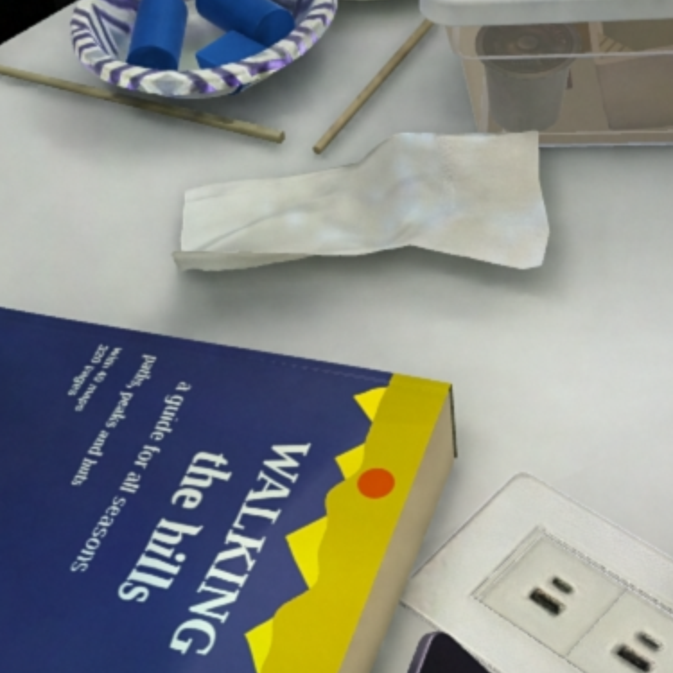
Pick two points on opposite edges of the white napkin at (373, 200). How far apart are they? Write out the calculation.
Actual size: about 18.1 cm
Edges: (184, 202), (543, 199)
Apparent size = sqrt((543 - 184)^2 + (202 - 199)^2) = 359 px
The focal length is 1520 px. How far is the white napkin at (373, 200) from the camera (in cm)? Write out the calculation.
Distance = focal length * actual size / apparent size = 1520 * 18.1 / 359 = 76.6 cm
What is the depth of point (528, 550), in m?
0.58
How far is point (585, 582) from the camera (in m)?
0.56
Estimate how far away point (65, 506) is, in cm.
57.8
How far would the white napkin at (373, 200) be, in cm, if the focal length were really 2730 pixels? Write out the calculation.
Distance = focal length * actual size / apparent size = 2730 * 18.1 / 359 = 137.6 cm
